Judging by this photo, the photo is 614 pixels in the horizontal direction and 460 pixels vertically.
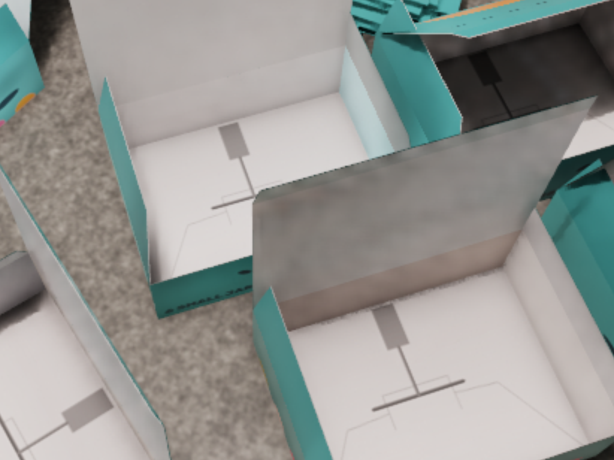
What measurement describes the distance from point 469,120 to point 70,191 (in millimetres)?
323

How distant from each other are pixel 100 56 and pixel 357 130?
22.2cm

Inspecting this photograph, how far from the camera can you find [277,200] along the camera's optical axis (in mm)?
495

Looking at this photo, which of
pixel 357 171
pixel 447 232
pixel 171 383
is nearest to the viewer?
pixel 357 171

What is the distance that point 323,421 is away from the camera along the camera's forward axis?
65.0 centimetres

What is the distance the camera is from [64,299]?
1.879ft

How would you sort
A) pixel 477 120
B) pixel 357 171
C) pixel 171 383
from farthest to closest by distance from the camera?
pixel 477 120, pixel 171 383, pixel 357 171

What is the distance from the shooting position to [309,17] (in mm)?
676

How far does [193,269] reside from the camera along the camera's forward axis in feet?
2.29

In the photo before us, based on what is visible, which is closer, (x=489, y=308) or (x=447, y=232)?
(x=447, y=232)

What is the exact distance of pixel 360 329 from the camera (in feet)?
2.24

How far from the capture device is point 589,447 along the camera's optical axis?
1.974 ft

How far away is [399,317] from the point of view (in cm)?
68.8

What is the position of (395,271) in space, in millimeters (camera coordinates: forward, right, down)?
(644, 59, 28)

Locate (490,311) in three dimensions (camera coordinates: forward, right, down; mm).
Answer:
(694, 133, 59)

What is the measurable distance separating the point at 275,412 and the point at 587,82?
380 mm

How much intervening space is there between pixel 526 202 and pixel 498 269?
4.11 inches

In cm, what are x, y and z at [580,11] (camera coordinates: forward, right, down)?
(80.3, 22.9, -18.4)

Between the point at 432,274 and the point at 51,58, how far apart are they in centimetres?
36.5

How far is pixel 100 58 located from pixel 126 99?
5.5 centimetres

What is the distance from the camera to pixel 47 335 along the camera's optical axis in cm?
66.8

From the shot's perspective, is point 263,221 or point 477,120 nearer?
point 263,221
